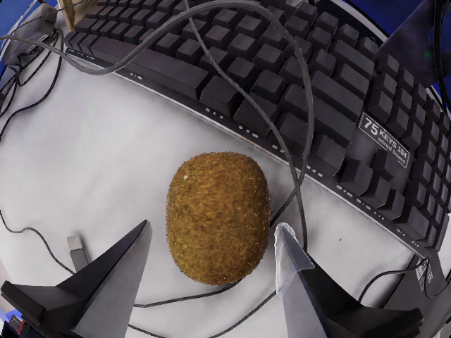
**Please give the horizontal and the vertical move that line up the jaws with the thin dark grey cable near (308, 145). (in m) Just the number. Use signs: + is right and down.**
(0.043, -0.050)

**The spot at (328, 127) relative to the end effector axis, up/down, as seen from the wrist camera (m)? Just the number. Positive means down.**
-0.054

**How far does the arm still need to advance before the fingertips are even with the thin dark grey cable near (308, 145) (m)? Just the number.**
0.006

